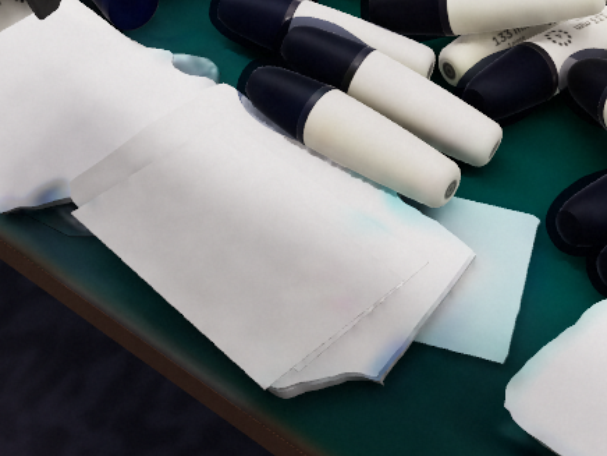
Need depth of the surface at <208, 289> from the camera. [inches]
21.6 inches
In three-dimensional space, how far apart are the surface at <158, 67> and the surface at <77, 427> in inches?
32.1 inches
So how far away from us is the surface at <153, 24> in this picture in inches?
28.1 inches
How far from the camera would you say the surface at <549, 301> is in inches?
22.2 inches
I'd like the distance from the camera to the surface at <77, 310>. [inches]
22.8 inches
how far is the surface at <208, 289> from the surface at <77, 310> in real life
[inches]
3.1 inches
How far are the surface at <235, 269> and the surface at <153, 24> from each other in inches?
8.9 inches
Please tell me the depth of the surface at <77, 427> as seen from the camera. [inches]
54.4 inches
